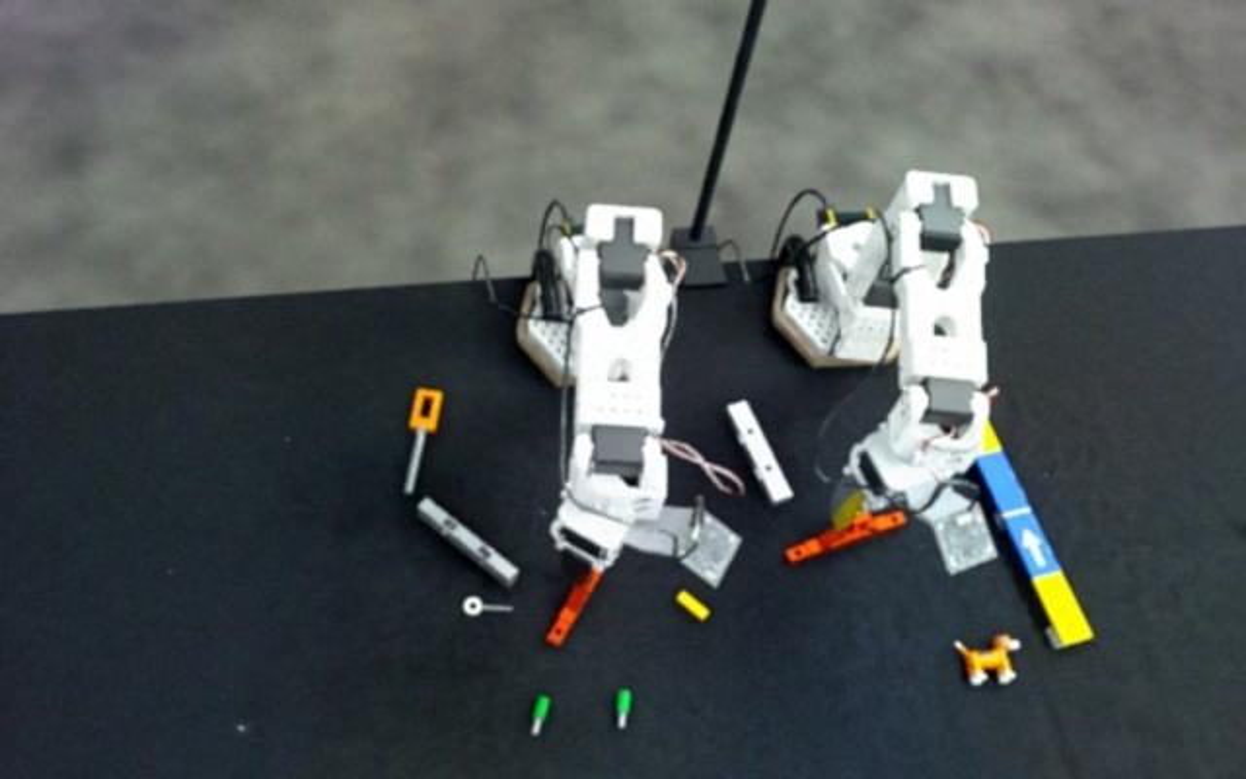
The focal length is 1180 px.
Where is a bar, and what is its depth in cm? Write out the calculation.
Pixel: (499, 565)
Edge pixels: (420, 504), (514, 580)
Apparent span = √((514 − 420)² + (580 − 504)²) = 121 px
Physical span ≈ 9.8 cm
Distance = focal length × physical span ÷ apparent span = 1180 × 9.8 ÷ 121 = 95.6 cm
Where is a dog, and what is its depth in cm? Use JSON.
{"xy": [989, 657], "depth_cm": 93.7}
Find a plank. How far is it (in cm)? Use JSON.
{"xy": [995, 474], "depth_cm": 101.8}
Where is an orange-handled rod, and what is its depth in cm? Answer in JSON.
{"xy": [427, 423], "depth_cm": 99.2}
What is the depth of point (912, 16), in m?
2.434
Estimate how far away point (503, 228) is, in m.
2.045
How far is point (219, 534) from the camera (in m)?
0.931
